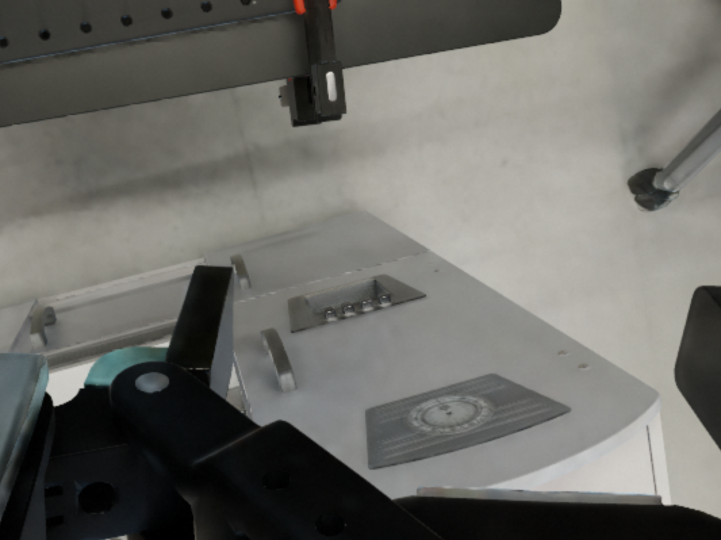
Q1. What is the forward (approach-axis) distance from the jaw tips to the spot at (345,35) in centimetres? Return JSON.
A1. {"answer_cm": 43.0}

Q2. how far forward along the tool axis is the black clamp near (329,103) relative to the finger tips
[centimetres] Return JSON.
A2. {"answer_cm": 37.2}

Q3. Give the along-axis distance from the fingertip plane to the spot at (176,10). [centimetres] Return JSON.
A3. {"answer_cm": 40.1}

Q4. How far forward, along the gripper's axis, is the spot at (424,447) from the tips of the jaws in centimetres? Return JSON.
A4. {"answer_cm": 27.8}

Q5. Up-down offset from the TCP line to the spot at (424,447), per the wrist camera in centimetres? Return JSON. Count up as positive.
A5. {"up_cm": -26.2}

